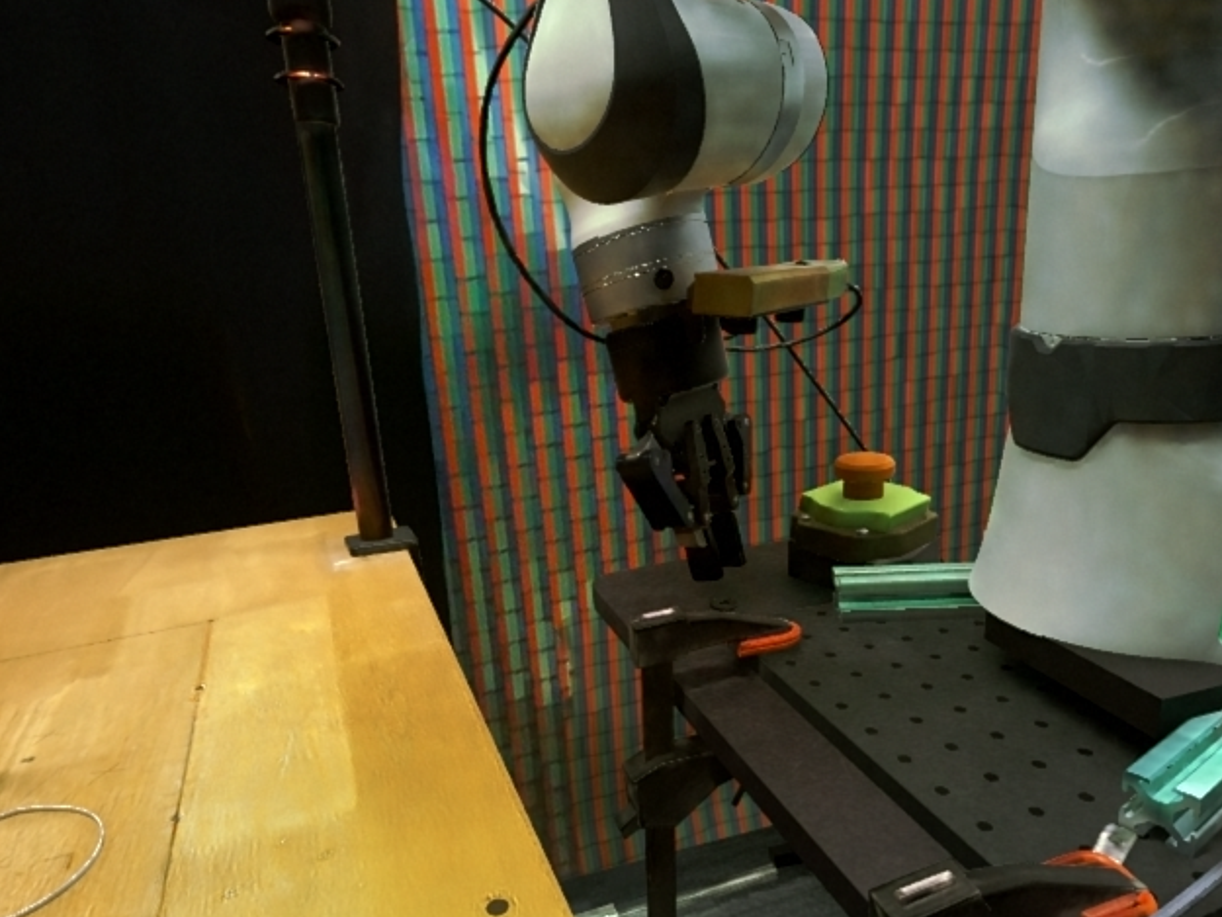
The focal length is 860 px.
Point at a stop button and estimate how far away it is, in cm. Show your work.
Location: (874, 528)
Opposite edges: (789, 534), (930, 498)
Apparent size = √((930 - 789)² + (534 - 498)²) = 146 px
True size ≈ 9.9 cm
Distance from the camera = focal length × true size / apparent size = 860 × 9.9 / 146 = 58.3 cm
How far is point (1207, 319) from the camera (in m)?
0.350
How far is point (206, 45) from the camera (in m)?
0.798
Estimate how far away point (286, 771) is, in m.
0.407
